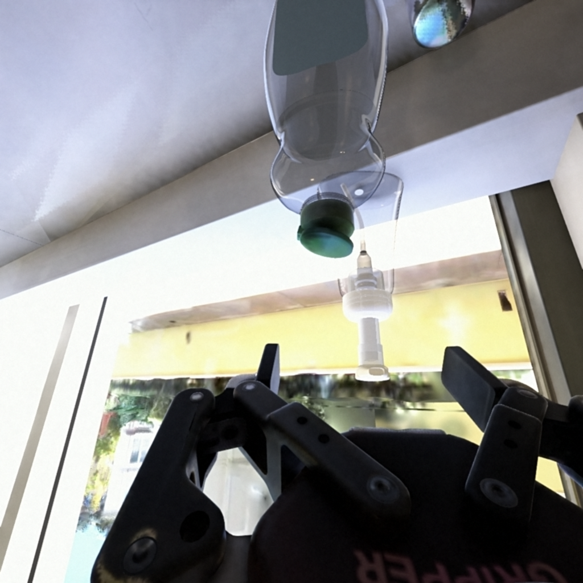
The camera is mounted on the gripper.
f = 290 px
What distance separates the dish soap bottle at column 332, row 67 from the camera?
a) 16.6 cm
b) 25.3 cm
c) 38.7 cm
a
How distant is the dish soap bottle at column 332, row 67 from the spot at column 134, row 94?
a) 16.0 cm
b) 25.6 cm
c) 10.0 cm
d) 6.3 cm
b
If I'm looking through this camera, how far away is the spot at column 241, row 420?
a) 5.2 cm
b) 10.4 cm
b
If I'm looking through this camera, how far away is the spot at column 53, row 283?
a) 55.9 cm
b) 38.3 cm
a
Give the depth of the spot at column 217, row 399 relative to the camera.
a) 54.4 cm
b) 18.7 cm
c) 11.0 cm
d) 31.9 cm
c
